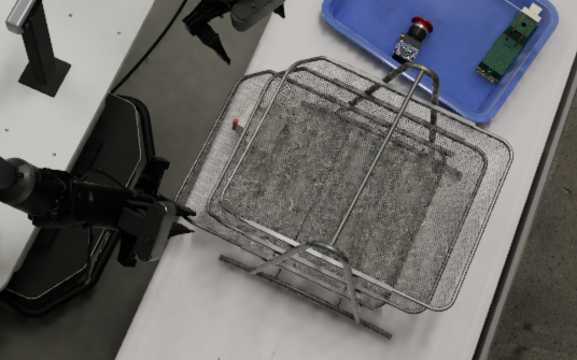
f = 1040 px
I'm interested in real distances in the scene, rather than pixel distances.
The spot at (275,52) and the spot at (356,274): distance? about 0.4 metres
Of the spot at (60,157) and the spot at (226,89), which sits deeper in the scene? the spot at (226,89)
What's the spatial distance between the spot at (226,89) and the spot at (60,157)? about 0.9 metres
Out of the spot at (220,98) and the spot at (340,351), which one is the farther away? the spot at (220,98)
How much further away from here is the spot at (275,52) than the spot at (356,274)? about 0.3 metres
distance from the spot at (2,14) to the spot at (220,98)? about 0.9 metres
